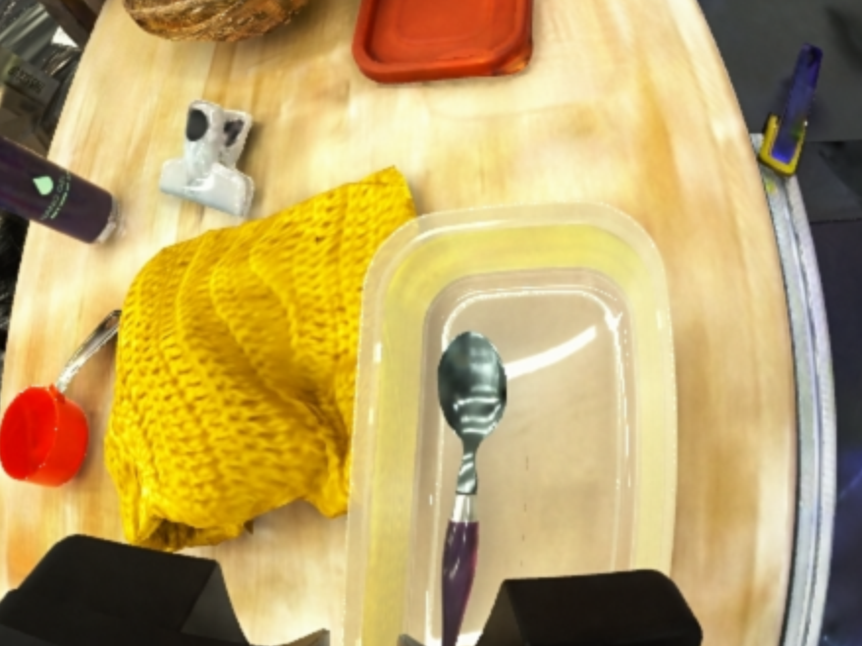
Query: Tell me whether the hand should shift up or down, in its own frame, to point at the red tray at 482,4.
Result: Up
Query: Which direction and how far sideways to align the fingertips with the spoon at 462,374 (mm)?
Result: Right 39 mm
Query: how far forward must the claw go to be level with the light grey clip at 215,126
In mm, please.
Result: 213 mm
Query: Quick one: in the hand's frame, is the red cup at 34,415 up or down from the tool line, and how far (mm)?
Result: Down 35 mm
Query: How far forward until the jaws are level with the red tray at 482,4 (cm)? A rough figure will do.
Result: 22 cm
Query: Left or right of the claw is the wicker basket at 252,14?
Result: Left
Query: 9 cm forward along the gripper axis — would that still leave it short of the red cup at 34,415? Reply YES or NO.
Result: YES
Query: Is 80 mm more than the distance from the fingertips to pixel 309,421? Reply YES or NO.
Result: NO
